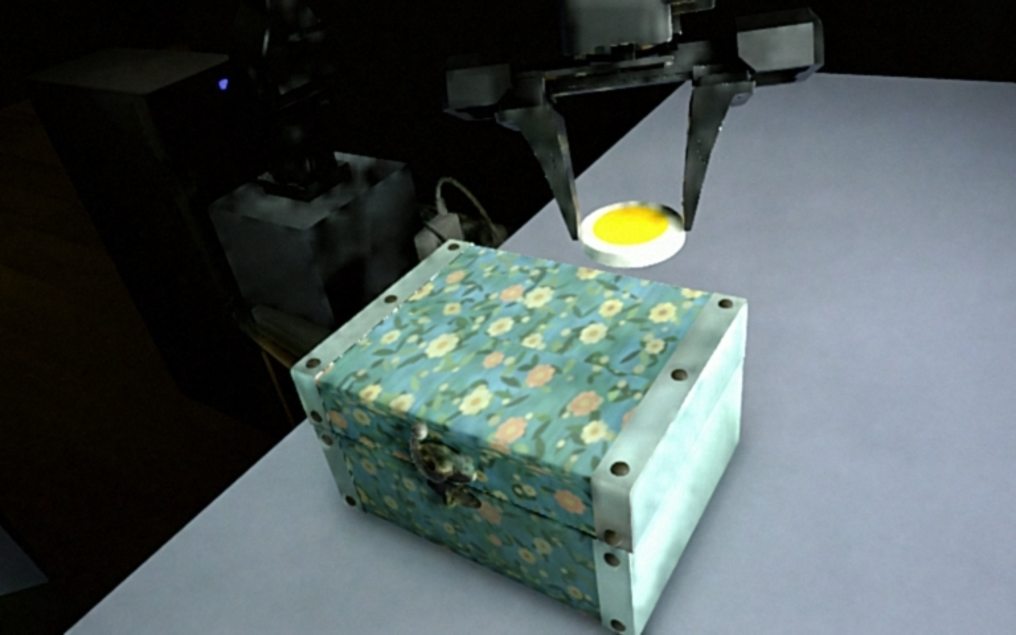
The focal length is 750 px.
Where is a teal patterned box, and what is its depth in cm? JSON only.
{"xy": [557, 393], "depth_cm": 28.9}
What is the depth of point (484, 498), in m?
0.30
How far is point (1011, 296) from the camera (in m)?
0.44
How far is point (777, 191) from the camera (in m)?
0.58
